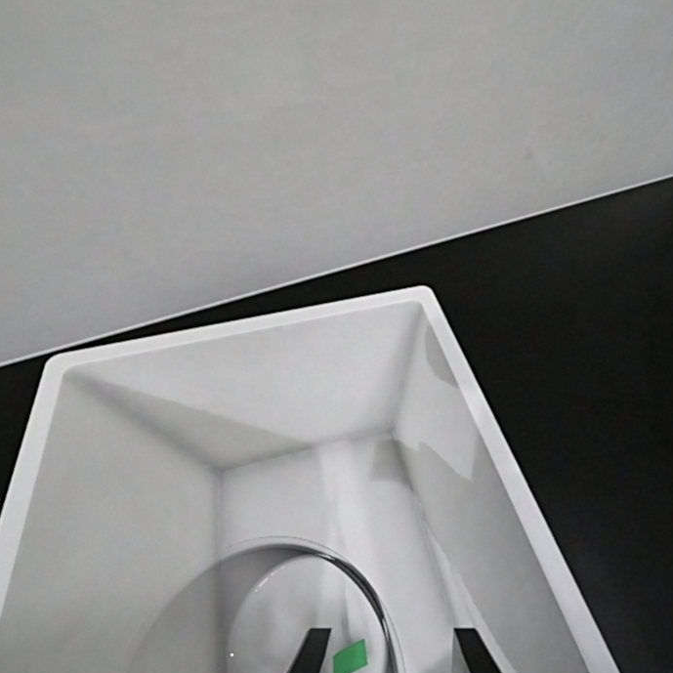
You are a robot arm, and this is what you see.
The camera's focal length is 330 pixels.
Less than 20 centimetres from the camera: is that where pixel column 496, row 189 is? No.
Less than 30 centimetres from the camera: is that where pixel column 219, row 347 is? Yes.
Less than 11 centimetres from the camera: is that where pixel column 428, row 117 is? No.
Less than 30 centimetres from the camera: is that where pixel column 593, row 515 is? Yes.
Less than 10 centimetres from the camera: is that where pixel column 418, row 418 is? No.
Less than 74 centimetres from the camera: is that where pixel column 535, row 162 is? Yes.
